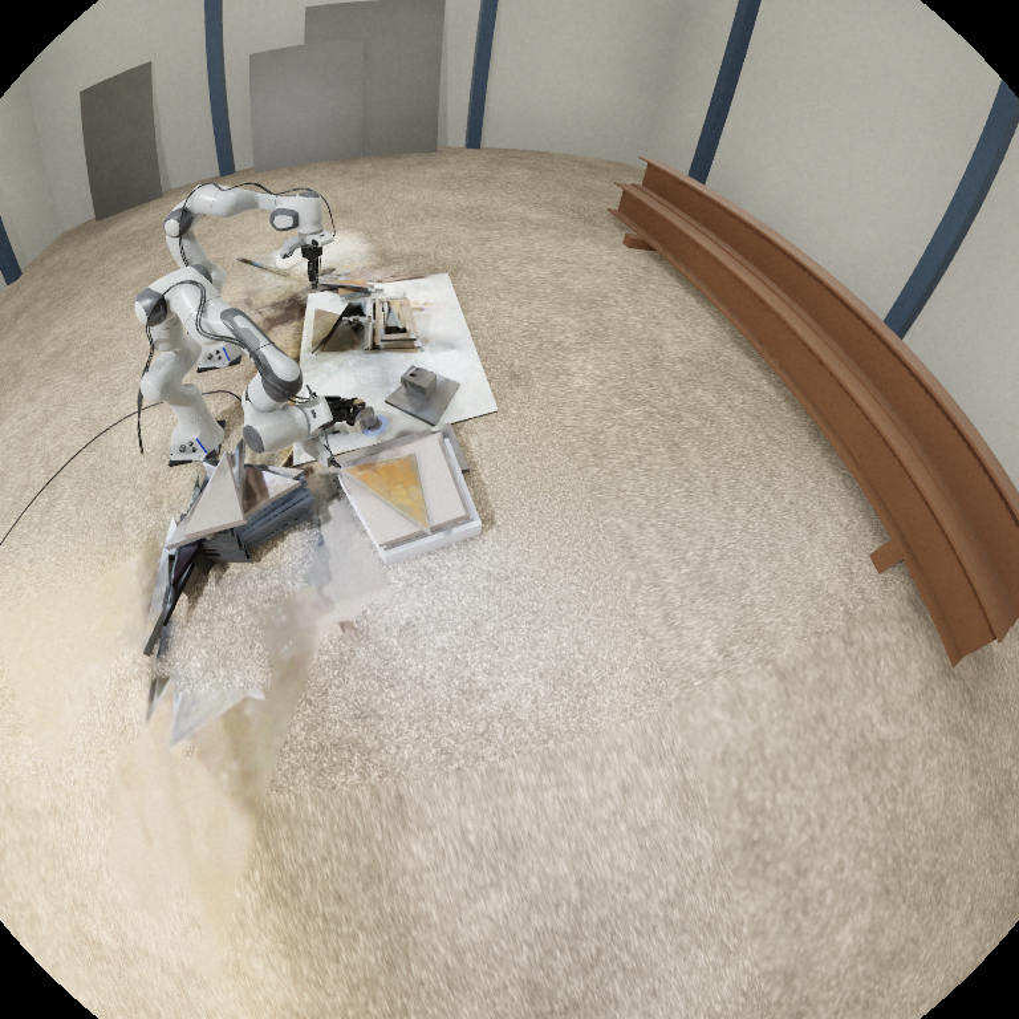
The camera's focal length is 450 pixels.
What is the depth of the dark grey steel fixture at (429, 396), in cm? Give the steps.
Real size: about 18.6 cm
Edges: (400, 382), (448, 405)
Size in pixels = sqrt((448 - 400)^2 + (405 - 382)^2) = 53 px
Distance from the camera = focal length * real size / size in pixels = 450 * 18.6 / 53 = 157.9 cm
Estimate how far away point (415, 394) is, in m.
1.488
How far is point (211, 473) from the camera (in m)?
1.059
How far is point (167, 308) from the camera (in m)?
0.761
